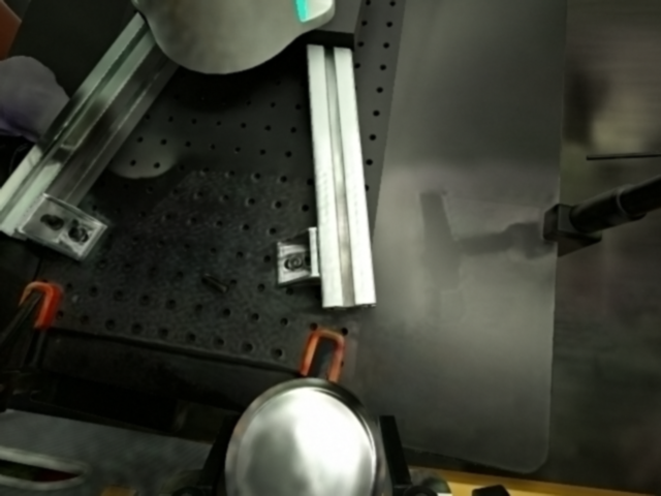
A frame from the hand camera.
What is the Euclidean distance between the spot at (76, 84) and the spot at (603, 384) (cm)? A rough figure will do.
126 cm
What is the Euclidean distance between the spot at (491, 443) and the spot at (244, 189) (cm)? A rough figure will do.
29 cm
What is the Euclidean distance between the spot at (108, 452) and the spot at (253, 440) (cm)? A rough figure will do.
22 cm
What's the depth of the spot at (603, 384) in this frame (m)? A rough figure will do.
0.97 m
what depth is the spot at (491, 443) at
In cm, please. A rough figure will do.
28 cm
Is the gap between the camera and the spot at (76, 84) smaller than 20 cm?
no
